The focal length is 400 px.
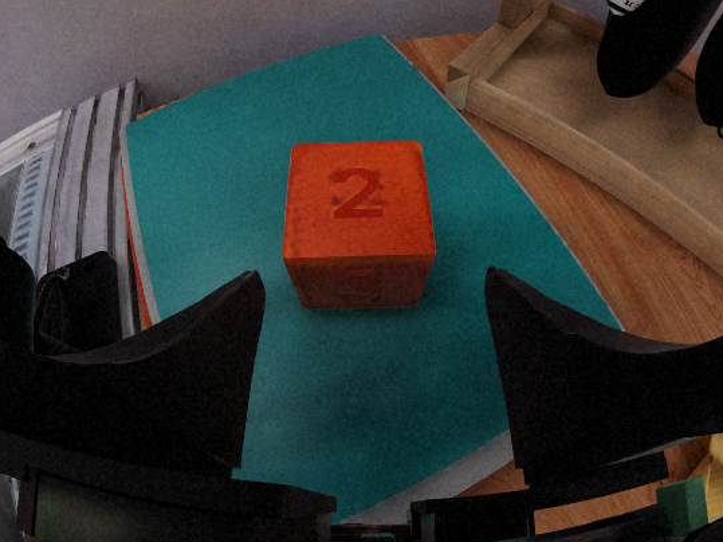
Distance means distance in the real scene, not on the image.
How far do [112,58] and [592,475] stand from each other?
0.457 meters

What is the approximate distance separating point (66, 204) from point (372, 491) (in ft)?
1.021

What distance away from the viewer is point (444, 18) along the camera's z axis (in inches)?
15.61

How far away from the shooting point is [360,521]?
6.65 inches

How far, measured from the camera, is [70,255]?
249mm

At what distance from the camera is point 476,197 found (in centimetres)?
24.2

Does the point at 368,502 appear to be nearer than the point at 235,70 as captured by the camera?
Yes

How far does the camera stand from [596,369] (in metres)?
0.074

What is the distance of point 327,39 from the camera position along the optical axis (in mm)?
385

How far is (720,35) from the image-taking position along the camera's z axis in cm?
16.0

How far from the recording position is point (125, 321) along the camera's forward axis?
0.746 feet

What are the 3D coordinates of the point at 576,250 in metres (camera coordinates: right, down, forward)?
(0.143, -0.014, 0.242)

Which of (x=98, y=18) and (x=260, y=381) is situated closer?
(x=260, y=381)

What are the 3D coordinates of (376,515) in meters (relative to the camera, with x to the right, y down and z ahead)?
(0.006, 0.118, 0.170)

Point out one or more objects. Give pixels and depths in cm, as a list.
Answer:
- orange cube (336, 259): 15.7 cm

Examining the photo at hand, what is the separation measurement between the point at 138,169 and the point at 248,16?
0.196 metres

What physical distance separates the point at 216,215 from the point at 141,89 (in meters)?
0.242

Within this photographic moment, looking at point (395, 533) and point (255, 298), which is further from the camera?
point (255, 298)
